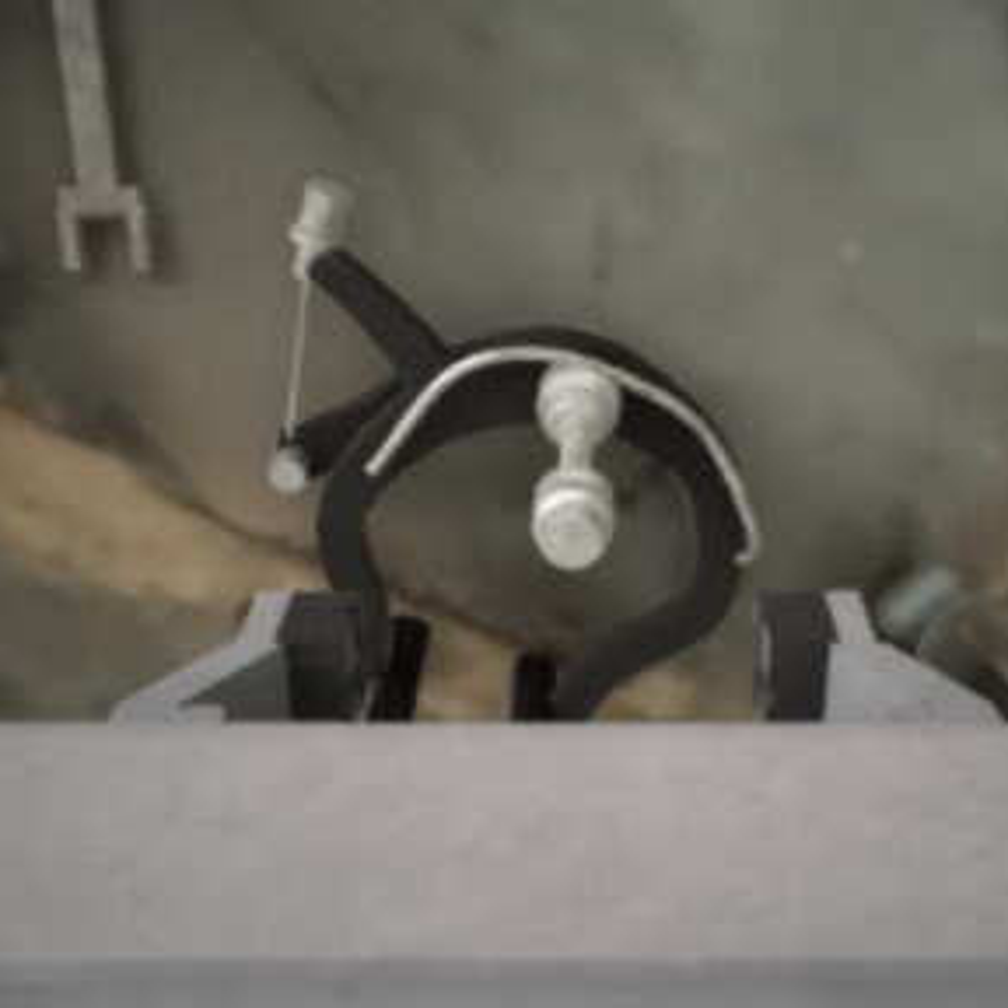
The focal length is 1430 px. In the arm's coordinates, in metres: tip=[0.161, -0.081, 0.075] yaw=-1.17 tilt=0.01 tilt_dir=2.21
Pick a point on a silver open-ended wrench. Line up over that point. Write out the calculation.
Silver open-ended wrench: at (82, 57)
Where the gripper would land: (563, 540)
Error right in the image ≈ -0.101 m
Error up in the image ≈ 0.064 m
Image right, in the arm's axes = (cos(yaw), sin(yaw)) = (cos(-1.17), sin(-1.17)) = (0.390, -0.921)
Image up, in the arm's axes = (-sin(yaw), cos(yaw)) = (0.921, 0.390)
Move = error right · image right + error up · image up = -0.101 · (0.390, -0.921) + 0.064 · (0.921, 0.390) = (0.020, 0.118) m
New position = tip + move = (0.161, -0.081) + (0.020, 0.118) = (0.181, 0.037) m
Length of the move = √(0.020² + 0.118²) = 0.120 m
Lined up already (within 0.02 m)? 0.120 ≥ 0.02, so no
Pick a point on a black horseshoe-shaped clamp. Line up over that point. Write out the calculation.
Black horseshoe-shaped clamp: at (456, 386)
Where the gripper would land: (563, 540)
Error right in the image ≈ -0.023 m
Error up in the image ≈ 0.002 m
Image right, in the arm's axes = (cos(yaw), sin(yaw)) = (cos(-1.17), sin(-1.17)) = (0.390, -0.921)
Image up, in the arm's axes = (-sin(yaw), cos(yaw)) = (0.921, 0.390)
Move = error right · image right + error up · image up = -0.023 · (0.390, -0.921) + 0.002 · (0.921, 0.390) = (-0.007, 0.022) m
New position = tip + move = (0.161, -0.081) + (-0.007, 0.022) = (0.154, -0.059) m
Length of the move = √((-0.007)² + 0.022²) = 0.023 m
Lined up already (within 0.02 m)? 0.023 ≥ 0.02, so no
